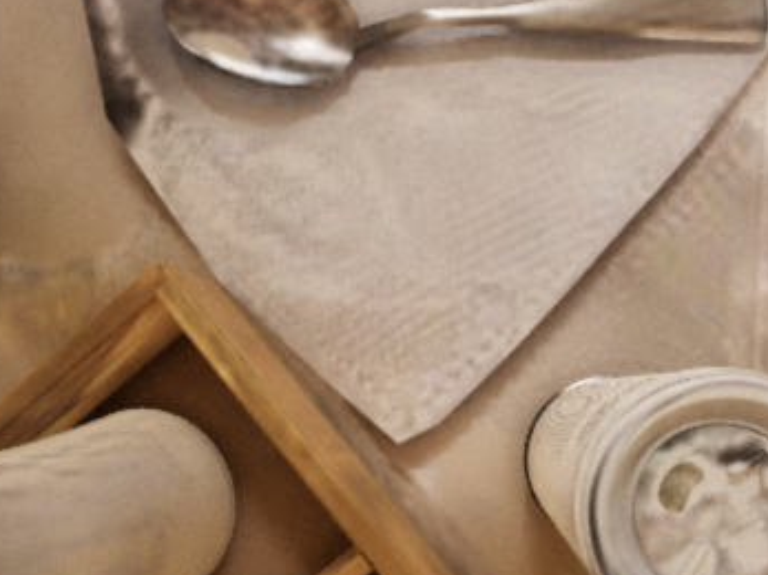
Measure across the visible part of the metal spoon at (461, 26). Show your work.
Physical span: about 18.3 cm
Edge pixels: (166, 22), (767, 31)
Span in pixels = sqrt((767 - 166)^2 + (31 - 22)^2) = 601 px
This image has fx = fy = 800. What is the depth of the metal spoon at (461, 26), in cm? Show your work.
Distance from the camera = focal length * physical span / span in pixels = 800 * 18.3 / 601 = 24.4 cm
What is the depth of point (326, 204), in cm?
26.1
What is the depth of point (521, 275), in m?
0.247
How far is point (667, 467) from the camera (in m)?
0.142
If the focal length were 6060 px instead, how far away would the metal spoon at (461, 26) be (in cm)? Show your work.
Distance from the camera = focal length * physical span / span in pixels = 6060 * 18.3 / 601 = 184.5 cm
